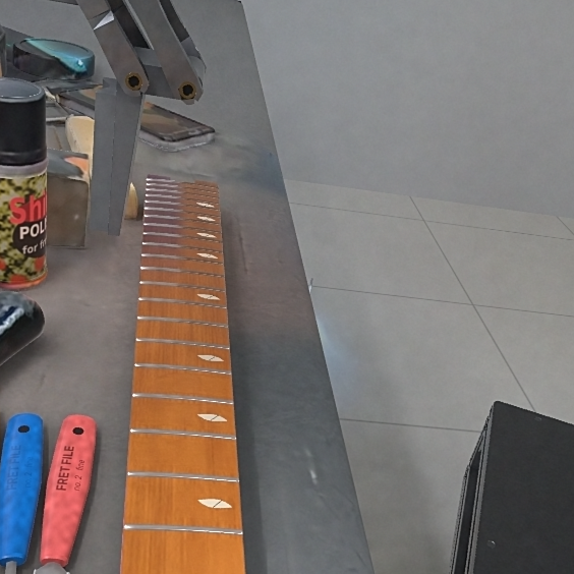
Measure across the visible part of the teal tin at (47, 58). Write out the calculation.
True size ~ 8.9 cm
Edges: (12, 53), (94, 65)
Apparent size = sqrt((94 - 12)**2 + (65 - 53)**2) = 83 px
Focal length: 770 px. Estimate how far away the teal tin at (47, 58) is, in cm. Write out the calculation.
Depth = focal length * true size / apparent size = 770 * 8.9 / 83 = 82.6 cm
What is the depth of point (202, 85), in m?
0.28
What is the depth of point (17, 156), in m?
0.42
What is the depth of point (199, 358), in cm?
38.8
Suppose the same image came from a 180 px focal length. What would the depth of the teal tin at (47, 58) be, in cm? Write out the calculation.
Depth = focal length * true size / apparent size = 180 * 8.9 / 83 = 19.3 cm
